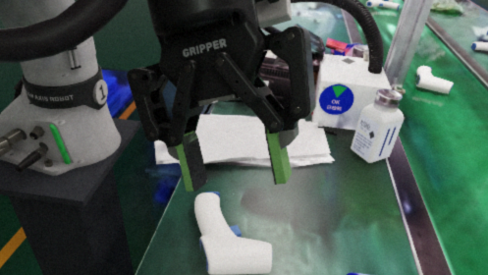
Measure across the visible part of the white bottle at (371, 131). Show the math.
Real span: about 6.9 cm
Edge pixels: (356, 127), (395, 139)
Span in the image = sqrt((395 - 356)^2 + (139 - 127)^2) = 41 px
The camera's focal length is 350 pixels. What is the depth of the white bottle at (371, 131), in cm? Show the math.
Distance from the camera = focal length * real span / span in the image = 350 * 6.9 / 41 = 58.9 cm
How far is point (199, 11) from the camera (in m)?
0.220
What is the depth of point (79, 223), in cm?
64.4
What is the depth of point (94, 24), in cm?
20.8
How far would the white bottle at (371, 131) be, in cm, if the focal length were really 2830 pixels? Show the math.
Distance from the camera = focal length * real span / span in the image = 2830 * 6.9 / 41 = 476.3 cm
